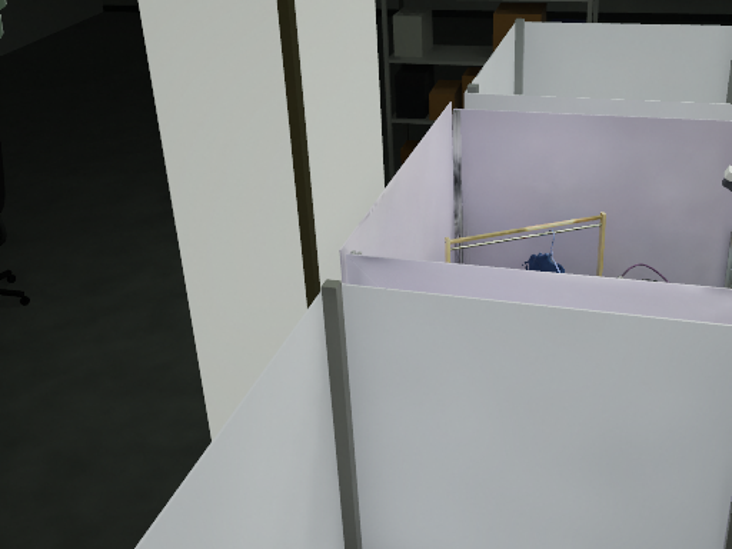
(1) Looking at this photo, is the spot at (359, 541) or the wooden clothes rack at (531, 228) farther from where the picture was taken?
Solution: The wooden clothes rack at (531, 228) lies farther out.
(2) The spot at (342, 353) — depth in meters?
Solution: Roughly 2.42 m from the viewpoint.
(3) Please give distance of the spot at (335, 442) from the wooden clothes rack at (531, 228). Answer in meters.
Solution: 1.22 m or so.
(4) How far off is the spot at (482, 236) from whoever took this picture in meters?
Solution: Maybe 3.33 m.
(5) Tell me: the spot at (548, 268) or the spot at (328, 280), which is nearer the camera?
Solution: It looks like the spot at (328, 280) is nearer.
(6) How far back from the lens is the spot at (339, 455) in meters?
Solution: About 2.58 m.
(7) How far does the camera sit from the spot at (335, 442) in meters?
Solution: 2.56 m, roughly.
